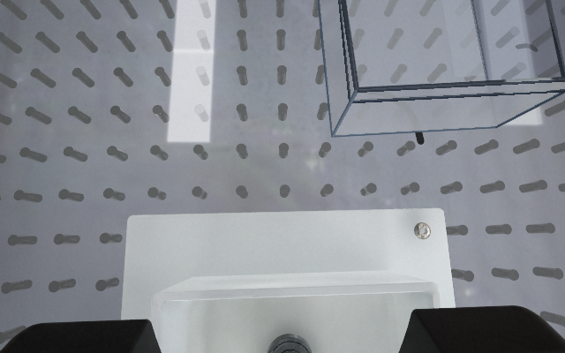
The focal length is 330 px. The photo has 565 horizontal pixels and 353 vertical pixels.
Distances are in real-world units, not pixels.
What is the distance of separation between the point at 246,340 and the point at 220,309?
2.1 centimetres

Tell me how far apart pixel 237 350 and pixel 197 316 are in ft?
0.089

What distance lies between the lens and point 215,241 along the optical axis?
0.579 feet

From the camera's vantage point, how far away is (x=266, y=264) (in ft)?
0.573

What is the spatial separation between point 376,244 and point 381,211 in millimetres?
18

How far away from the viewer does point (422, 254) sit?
0.177 meters

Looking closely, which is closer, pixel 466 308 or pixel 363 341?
pixel 466 308

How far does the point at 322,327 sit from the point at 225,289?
71 mm

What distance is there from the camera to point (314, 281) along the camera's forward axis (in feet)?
0.447

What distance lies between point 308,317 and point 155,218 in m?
0.097

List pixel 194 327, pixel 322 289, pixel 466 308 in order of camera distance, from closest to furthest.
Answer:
pixel 466 308
pixel 322 289
pixel 194 327

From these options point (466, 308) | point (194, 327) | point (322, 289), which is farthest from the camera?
point (194, 327)

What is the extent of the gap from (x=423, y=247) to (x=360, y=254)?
0.114ft

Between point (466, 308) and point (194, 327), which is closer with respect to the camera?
point (466, 308)

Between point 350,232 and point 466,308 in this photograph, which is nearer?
point 466,308

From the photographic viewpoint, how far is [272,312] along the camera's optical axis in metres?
0.170

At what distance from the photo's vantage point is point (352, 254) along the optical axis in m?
0.176

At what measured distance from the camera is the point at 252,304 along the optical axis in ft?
0.559

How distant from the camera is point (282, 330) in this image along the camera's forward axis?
0.168m

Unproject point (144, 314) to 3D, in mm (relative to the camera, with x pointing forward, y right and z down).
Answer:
(169, -71, 71)

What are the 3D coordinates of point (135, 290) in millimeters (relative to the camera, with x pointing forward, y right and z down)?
(171, -77, 60)

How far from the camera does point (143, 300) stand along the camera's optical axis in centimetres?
17.0

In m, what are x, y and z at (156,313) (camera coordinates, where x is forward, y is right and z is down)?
(0.121, -0.046, 0.051)
